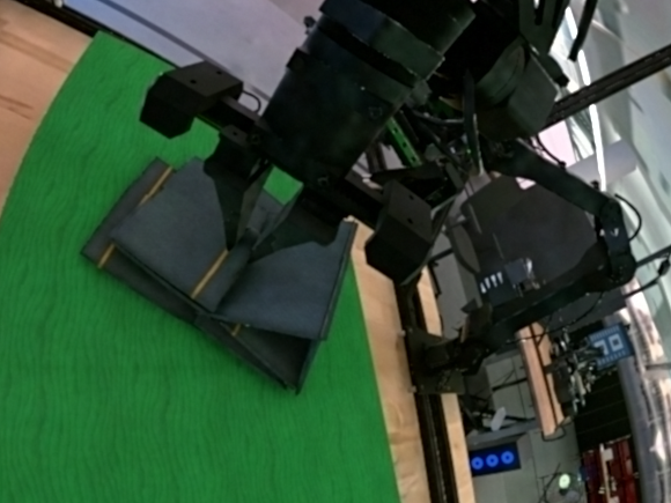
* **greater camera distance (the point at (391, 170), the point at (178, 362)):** point at (391, 170)
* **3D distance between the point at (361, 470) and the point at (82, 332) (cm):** 26
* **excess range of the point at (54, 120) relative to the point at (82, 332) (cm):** 3
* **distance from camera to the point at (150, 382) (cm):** 19
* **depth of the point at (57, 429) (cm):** 13
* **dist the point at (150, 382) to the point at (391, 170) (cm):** 27
